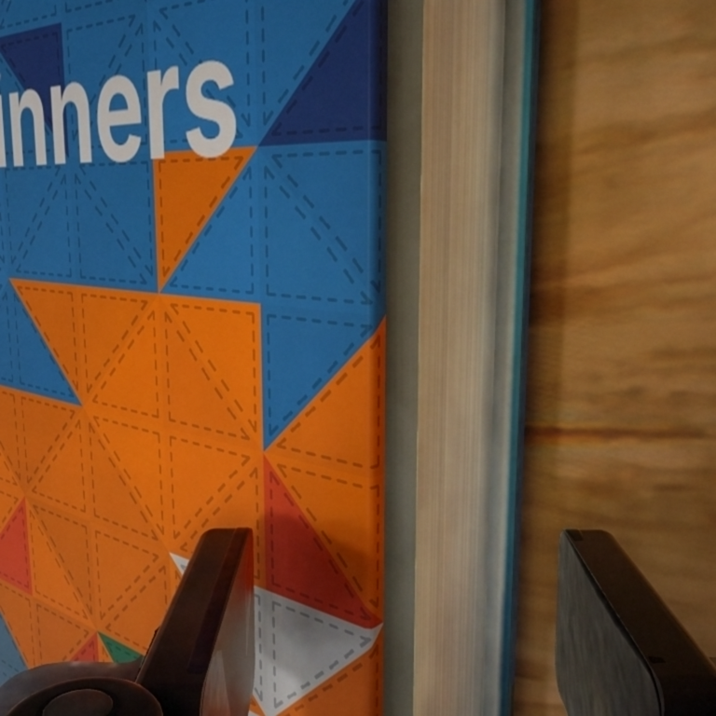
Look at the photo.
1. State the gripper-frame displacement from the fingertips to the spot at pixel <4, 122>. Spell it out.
six centimetres left, then six centimetres up, then four centimetres forward
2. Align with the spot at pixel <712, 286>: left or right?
right
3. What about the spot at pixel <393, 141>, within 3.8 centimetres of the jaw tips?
no
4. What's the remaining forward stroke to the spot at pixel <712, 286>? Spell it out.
two centimetres
